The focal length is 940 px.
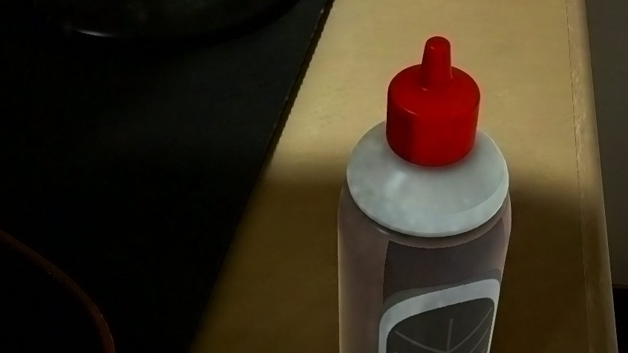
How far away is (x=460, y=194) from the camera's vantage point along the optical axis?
0.197 m

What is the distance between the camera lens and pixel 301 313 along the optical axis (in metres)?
0.306

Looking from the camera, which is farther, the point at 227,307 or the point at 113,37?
the point at 113,37

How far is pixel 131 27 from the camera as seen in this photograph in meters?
0.401

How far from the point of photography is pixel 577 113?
37.6cm

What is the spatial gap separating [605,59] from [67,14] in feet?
2.277

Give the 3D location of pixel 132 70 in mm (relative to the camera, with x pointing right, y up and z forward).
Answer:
(-76, 45, 397)

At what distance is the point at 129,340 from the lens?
0.297m

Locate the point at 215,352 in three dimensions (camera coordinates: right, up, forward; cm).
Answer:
(-3.1, -5.5, 29.6)

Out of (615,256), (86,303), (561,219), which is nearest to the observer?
(86,303)

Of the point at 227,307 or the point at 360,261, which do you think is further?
the point at 227,307

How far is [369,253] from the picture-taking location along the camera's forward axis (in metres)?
0.207

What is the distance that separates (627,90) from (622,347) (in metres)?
0.388

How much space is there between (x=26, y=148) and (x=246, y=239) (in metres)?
0.098

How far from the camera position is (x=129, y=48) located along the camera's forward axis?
0.403 metres

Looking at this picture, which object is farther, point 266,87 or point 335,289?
point 266,87

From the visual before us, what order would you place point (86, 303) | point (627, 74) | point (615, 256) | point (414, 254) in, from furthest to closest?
point (615, 256) → point (627, 74) → point (86, 303) → point (414, 254)

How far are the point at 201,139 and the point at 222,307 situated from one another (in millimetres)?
81

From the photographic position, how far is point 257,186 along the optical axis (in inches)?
13.77

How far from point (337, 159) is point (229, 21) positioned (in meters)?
0.090

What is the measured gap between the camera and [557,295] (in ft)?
1.013

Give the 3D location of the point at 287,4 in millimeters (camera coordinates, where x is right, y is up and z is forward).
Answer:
(-12, 79, 431)

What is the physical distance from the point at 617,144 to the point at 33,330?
86.2 cm
